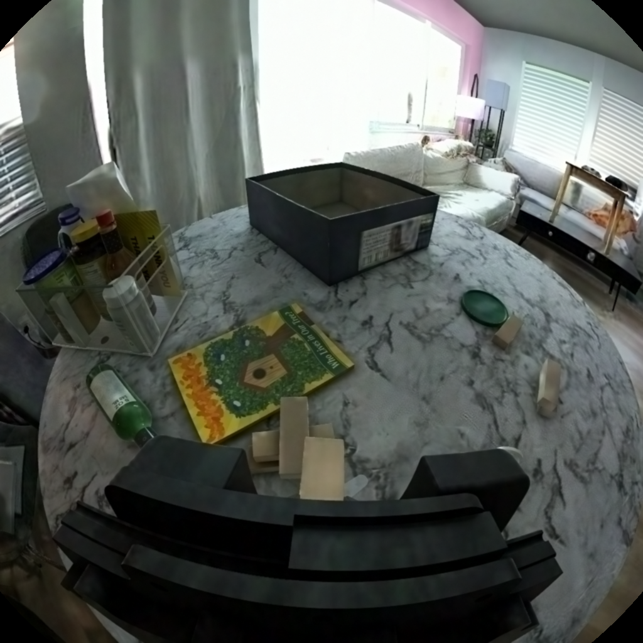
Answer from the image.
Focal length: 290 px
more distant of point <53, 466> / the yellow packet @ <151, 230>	the yellow packet @ <151, 230>
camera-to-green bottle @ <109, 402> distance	24 cm
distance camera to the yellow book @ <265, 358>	34 cm
